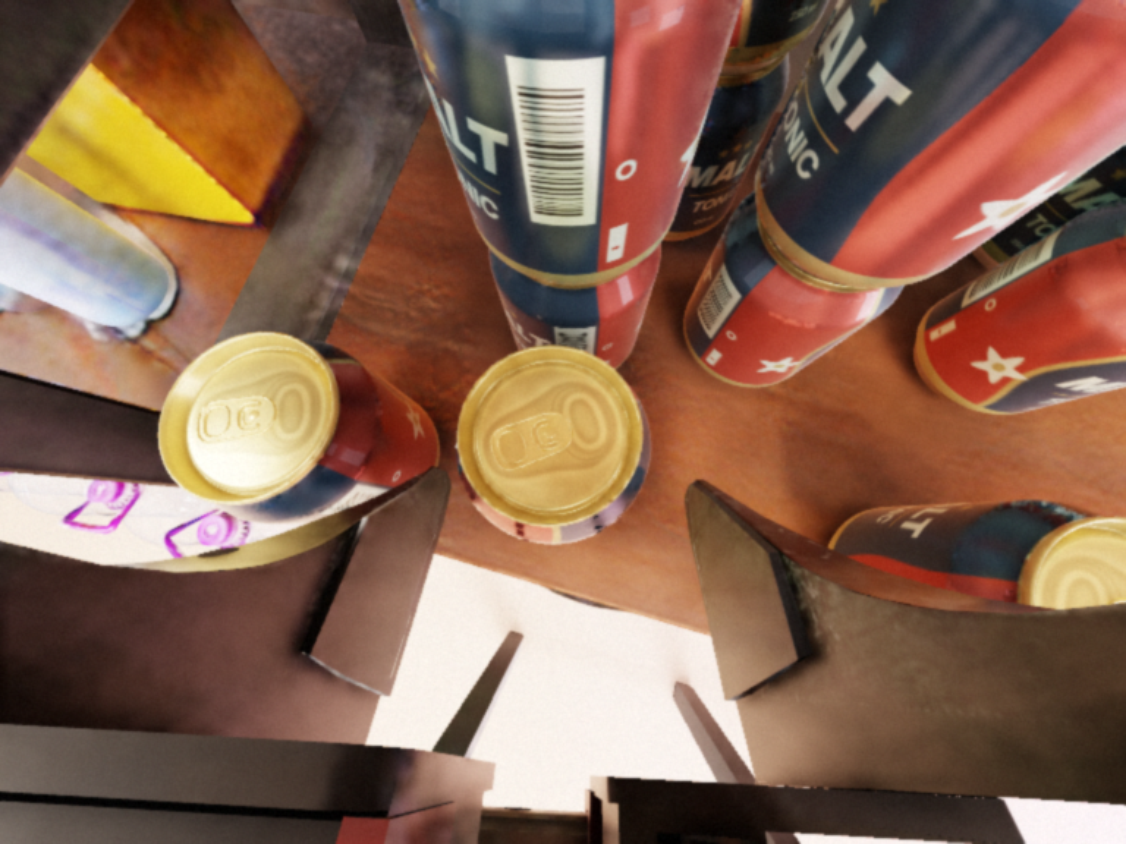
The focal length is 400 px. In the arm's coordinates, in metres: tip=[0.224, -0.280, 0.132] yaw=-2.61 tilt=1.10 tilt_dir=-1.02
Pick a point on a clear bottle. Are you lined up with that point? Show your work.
Clear bottle: pixel (49, 267)
Going straight down, the gripper lands at: (568, 485)
Gap right in the picture ~ -0.252 m
Gap up in the picture ~ 0.090 m
Picture right, in the arm's axes = (cos(yaw), sin(yaw)) = (cos(-2.61), sin(-2.61)) = (-0.862, -0.507)
Picture up, in the arm's axes = (-sin(yaw), cos(yaw)) = (0.507, -0.862)
Move = gap right * picture right + gap up * picture up = -0.252 * (-0.862, -0.507) + 0.090 * (0.507, -0.862) = (0.263, 0.050) m
Target = tip + move = (0.224, -0.280) + (0.263, 0.050) = (0.487, -0.230) m
Distance to move = sqrt(0.263**2 + 0.050**2) = 0.268 m
Lined up (within 0.02 m)? 0.268 >= 0.02, so no
